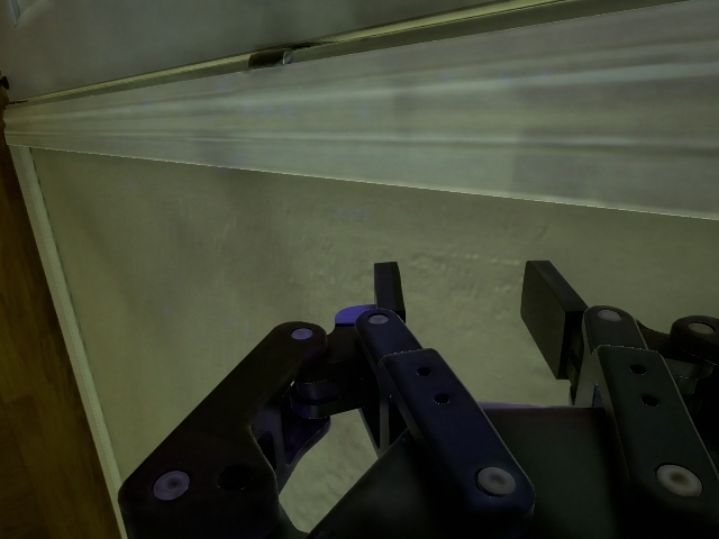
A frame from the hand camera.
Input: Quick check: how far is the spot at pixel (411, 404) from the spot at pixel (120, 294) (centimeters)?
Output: 72.8 cm
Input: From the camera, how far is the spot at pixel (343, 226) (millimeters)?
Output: 312 mm
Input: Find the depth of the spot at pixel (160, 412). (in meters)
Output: 0.747 m
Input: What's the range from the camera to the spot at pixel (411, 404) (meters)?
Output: 0.088 m
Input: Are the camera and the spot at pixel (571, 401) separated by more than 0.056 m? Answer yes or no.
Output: yes
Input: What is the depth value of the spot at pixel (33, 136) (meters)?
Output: 0.804 m
